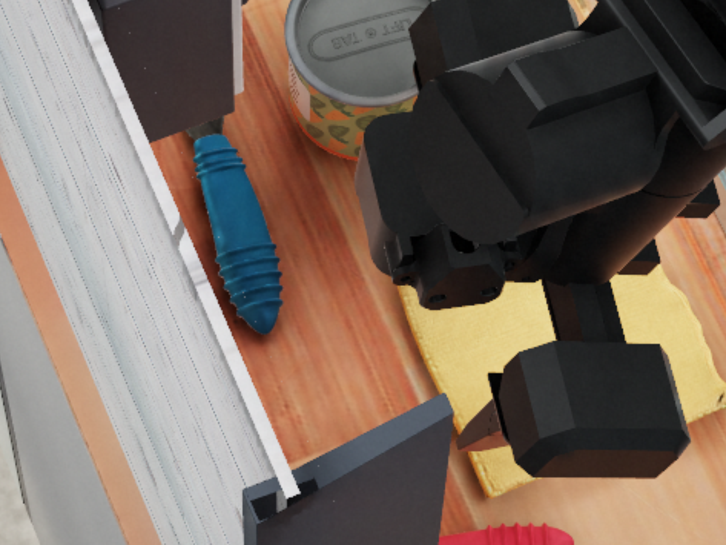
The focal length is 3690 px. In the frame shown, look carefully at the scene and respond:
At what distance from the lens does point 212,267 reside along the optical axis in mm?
1461

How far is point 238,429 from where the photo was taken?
3.413 ft

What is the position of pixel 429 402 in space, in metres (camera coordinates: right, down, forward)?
(0.018, 0.036, 1.005)

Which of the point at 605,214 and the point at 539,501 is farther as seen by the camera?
the point at 539,501

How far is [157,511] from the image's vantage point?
138.5 centimetres

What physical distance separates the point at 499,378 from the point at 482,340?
15.2 cm

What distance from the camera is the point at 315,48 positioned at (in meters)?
1.442

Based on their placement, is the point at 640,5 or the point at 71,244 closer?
the point at 640,5

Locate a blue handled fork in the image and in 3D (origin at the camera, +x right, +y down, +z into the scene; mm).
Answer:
(235, 251), at (-50, -8, 1446)

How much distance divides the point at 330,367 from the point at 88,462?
0.104 m

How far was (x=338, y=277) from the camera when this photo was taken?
1.461m

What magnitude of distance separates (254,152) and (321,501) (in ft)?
1.605

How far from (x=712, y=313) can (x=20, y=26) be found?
0.363 meters

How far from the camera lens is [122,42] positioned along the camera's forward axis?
1073 millimetres

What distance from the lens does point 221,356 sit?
101.7cm

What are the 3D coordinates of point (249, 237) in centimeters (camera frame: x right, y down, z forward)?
(-4.5, -1.4, 144.9)

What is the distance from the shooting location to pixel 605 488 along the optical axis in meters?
1.430

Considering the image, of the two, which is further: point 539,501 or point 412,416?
point 539,501
